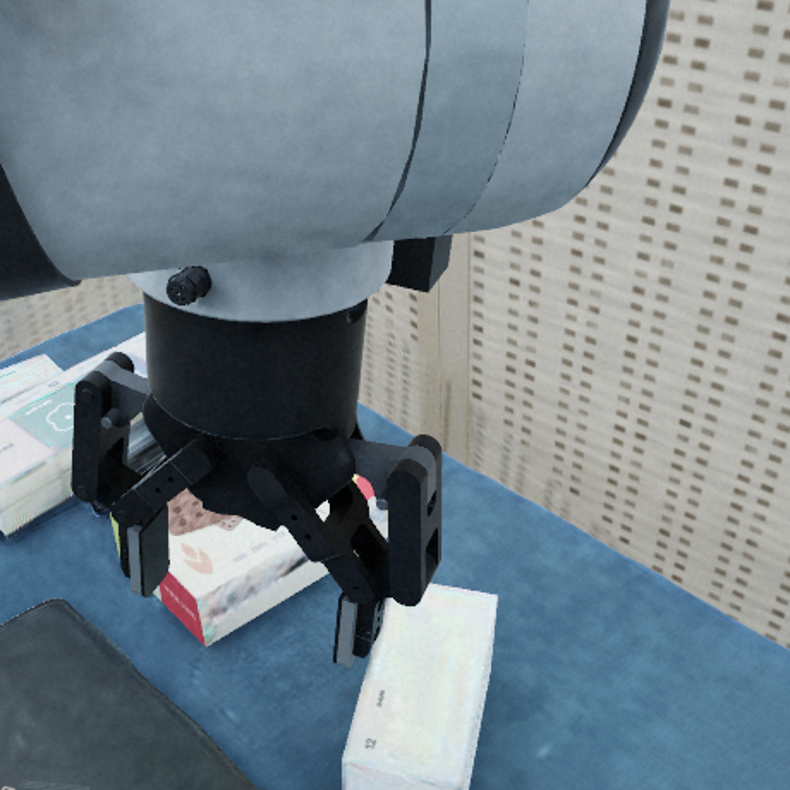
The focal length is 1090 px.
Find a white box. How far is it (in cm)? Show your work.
Location: (395, 727)
Edge pixels: (357, 707), (478, 730)
Size in pixels = √((478 − 357)² + (730 − 707)²) = 123 px
Real size ≈ 6.0 cm
Distance from the camera = focal length × real size / size in pixels = 1090 × 6.0 / 123 = 53.2 cm
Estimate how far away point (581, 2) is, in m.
0.193
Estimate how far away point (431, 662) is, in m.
0.560
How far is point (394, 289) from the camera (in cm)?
118.4
